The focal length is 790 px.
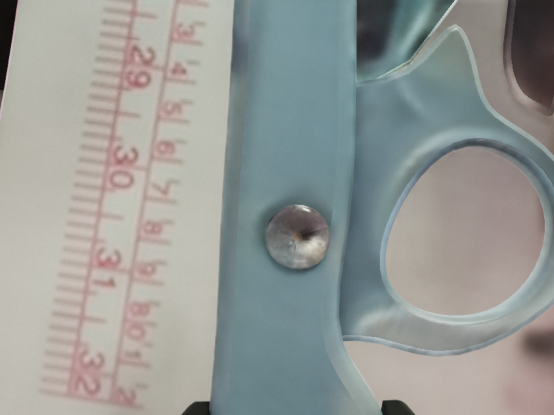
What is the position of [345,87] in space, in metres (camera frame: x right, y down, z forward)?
(0.009, -0.016, 0.108)

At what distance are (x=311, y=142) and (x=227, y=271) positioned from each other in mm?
21

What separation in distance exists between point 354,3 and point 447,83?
0.02 metres

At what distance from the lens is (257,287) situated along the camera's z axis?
4.19 inches

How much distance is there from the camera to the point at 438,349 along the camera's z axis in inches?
4.26

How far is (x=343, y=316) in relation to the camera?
0.357 feet

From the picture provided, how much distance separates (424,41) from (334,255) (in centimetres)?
3.4

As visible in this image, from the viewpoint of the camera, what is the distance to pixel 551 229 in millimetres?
111

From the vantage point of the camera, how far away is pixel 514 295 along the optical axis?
0.368 feet

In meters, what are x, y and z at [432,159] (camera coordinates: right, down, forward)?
(0.022, -0.007, 0.110)

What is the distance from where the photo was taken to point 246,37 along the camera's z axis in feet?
0.35

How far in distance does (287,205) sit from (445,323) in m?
0.03

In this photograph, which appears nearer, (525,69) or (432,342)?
(432,342)

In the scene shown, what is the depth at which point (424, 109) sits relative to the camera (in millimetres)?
110

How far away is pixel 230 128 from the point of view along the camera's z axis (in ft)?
0.36

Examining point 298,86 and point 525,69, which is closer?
point 298,86

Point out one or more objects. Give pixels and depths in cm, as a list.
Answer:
- light blue scissors (296, 210): 10.6 cm
